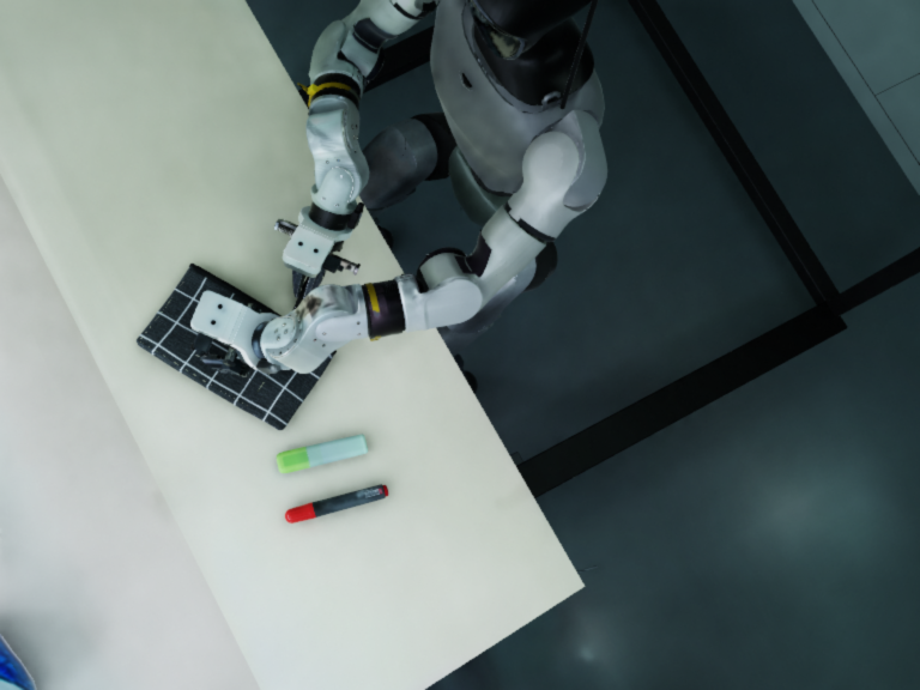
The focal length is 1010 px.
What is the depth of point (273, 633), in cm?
120.2
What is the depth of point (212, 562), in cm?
121.2
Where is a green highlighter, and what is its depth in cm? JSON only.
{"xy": [326, 451], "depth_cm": 124.8}
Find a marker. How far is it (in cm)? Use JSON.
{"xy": [361, 495], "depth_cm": 123.7}
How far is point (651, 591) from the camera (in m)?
2.064
